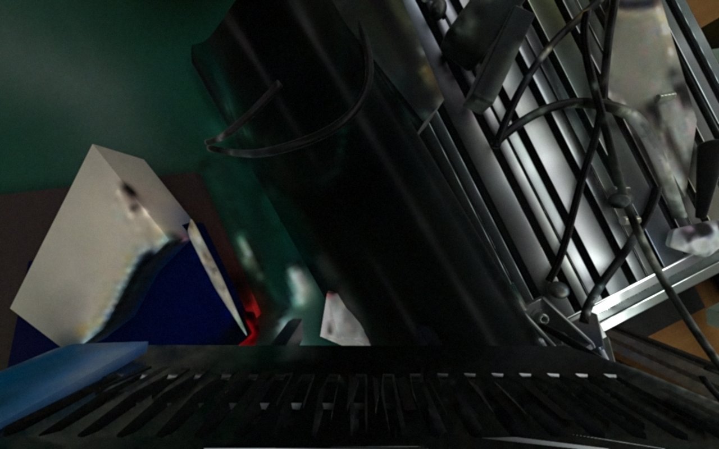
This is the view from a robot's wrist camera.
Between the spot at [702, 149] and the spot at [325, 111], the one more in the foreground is the spot at [325, 111].
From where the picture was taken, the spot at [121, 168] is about 7 inches away.
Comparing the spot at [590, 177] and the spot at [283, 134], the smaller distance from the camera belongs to the spot at [283, 134].
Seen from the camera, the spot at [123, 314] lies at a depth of 7 inches.
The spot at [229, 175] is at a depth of 8 inches.
